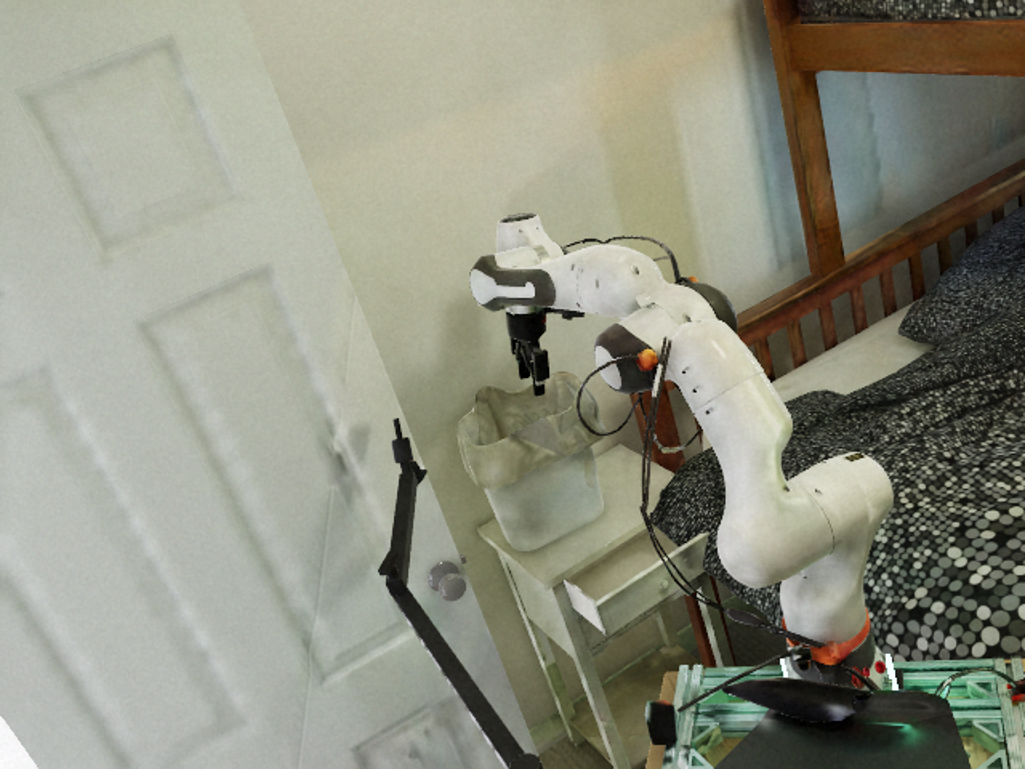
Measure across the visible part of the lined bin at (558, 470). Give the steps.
Actual size ≈ 32.4 cm
Edge pixels: (508, 391), (570, 531)
Size in the image = sqrt((570 - 508)^2 + (531 - 391)^2) = 153 px
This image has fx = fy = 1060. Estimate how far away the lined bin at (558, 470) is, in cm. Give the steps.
Depth = focal length * actual size / size in the image = 1060 * 32.4 / 153 = 224.5 cm
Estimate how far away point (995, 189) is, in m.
2.638
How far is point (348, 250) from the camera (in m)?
2.049
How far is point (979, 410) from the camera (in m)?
2.036
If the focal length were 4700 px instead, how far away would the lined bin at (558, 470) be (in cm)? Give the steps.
Depth = focal length * actual size / size in the image = 4700 * 32.4 / 153 = 995.3 cm
